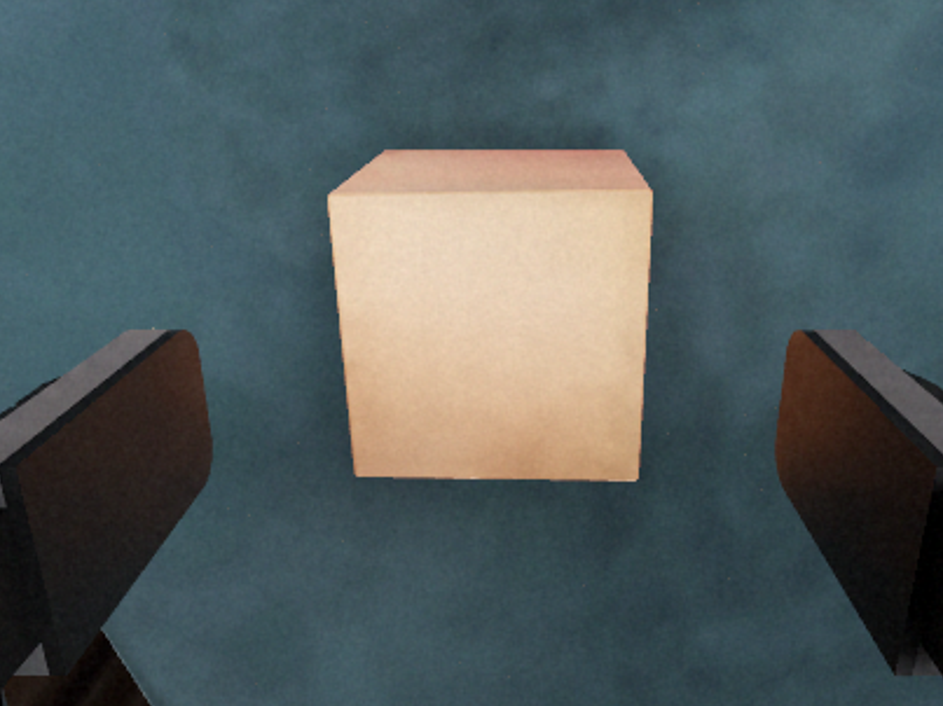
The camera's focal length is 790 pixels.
Need the left-right offset of the spot at pixel (408, 391) wrt the fingertips. (in mm)
Maybe 15 mm left.
Quick one: fingertip distance to the cube at pixel (497, 321)? (in mm)
23 mm in a straight line.
Should the hand be moved left or right to match up with the spot at pixel (274, 232)?
Left for the spot at pixel (274, 232).
Looking through the gripper camera, what's the vertical distance between the gripper's aim line and the spot at pixel (408, 391)? (in mm)
Estimate: 11 mm down.
How far ahead of the fingertips, along the gripper's axis, is the spot at pixel (820, 120)? (in mm)
72 mm along the approach axis.
need to line up on the spot at pixel (820, 120), how much each way
(in mm)
The move is 66 mm right and 29 mm up.
how far ahead along the gripper direction is the spot at pixel (274, 232)
(in mm)
73 mm.
